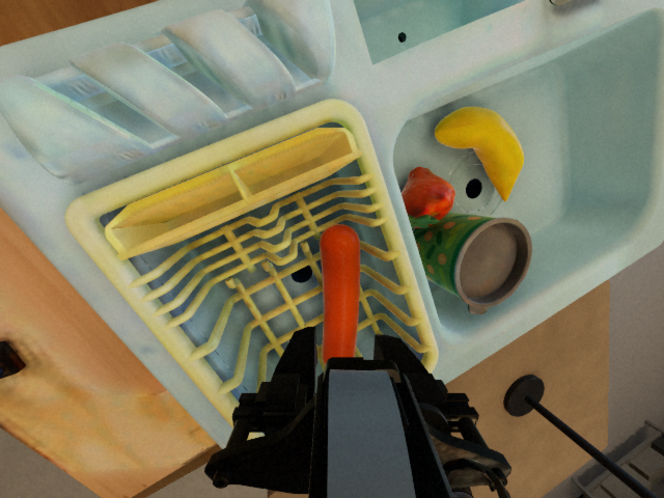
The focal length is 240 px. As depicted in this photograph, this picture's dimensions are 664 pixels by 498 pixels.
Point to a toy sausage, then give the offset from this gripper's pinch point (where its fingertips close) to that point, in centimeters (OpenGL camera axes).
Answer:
(343, 298), offset (0.0, 2.6, -1.1)

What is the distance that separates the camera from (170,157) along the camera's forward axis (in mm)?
99

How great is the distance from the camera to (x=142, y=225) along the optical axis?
113mm

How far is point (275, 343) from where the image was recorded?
0.595 feet

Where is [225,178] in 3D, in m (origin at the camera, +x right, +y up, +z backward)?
(-0.048, 0.031, -0.106)

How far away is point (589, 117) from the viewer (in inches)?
7.99

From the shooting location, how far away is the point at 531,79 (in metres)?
0.200

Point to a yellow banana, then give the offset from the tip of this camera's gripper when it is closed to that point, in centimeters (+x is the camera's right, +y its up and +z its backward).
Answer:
[466,129], offset (8.7, 14.3, -2.4)

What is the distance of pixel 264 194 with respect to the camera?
10.6cm

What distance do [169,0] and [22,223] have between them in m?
0.101

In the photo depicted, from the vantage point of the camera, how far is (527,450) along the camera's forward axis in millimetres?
445

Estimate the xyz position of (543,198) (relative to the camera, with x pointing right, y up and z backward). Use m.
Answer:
(0.212, 0.050, -0.237)

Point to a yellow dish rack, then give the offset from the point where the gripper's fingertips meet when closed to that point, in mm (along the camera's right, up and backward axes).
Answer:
[287, 162], offset (-31, 104, 17)

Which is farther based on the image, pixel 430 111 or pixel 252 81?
pixel 430 111

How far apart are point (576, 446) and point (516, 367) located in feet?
1.118

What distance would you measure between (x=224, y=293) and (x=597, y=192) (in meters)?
0.340

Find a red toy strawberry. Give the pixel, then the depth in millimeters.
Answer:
[420, 200], 156 millimeters

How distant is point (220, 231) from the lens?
14.0cm

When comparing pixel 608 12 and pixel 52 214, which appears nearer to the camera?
pixel 52 214

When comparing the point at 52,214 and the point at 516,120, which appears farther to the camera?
the point at 516,120

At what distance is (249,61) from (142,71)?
1.33 inches
